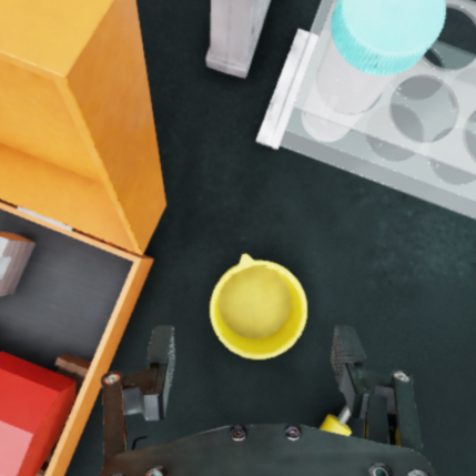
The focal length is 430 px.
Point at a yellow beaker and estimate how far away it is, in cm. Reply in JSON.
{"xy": [259, 321], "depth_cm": 25.2}
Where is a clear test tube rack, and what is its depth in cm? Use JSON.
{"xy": [464, 130], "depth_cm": 19.1}
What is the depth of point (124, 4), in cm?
9.6
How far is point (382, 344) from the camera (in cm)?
25.7
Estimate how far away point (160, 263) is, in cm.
25.7
